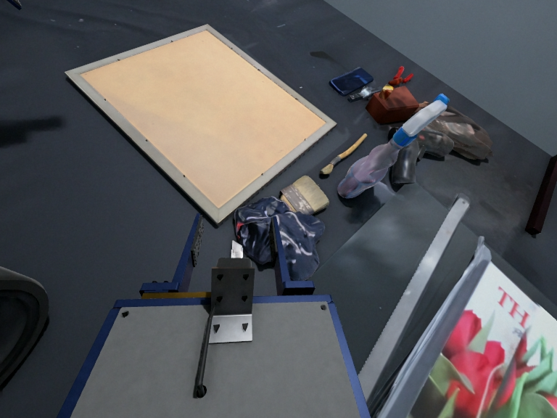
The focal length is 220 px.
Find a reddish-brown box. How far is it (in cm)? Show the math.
Location: (397, 109)
Edges: (368, 112), (415, 100)
Size in pixels = √((415 - 368)² + (112 - 100)²) = 49 px
Physical size ≈ 12.5 cm
Depth = focal length × physical size / size in pixels = 220 × 12.5 / 49 = 56.1 cm
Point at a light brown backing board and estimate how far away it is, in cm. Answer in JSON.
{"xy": [227, 107], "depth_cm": 50.4}
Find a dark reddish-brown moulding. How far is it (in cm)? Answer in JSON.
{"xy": [549, 184], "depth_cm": 57.3}
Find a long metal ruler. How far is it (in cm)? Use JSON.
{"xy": [388, 346], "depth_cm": 35.3}
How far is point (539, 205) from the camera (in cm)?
53.8
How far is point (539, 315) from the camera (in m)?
0.415
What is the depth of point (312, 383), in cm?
12.4
